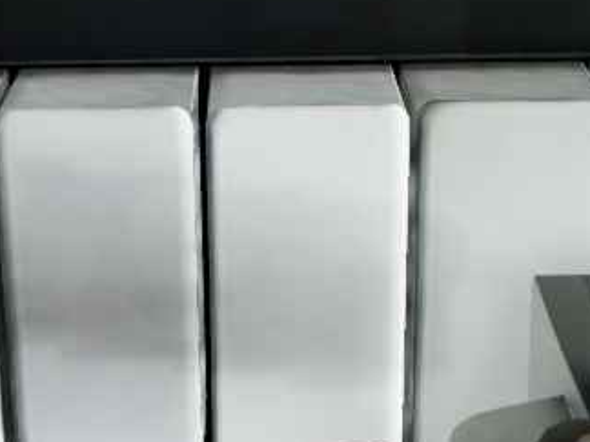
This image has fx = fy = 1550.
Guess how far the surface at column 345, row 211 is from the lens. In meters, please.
About 0.17 meters

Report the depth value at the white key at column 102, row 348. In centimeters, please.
About 18 centimeters

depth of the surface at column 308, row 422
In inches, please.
About 7 inches

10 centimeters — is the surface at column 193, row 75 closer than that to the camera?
No

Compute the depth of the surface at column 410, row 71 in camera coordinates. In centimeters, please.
About 19 centimeters

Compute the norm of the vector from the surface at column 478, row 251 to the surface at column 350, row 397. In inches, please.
About 1 inch

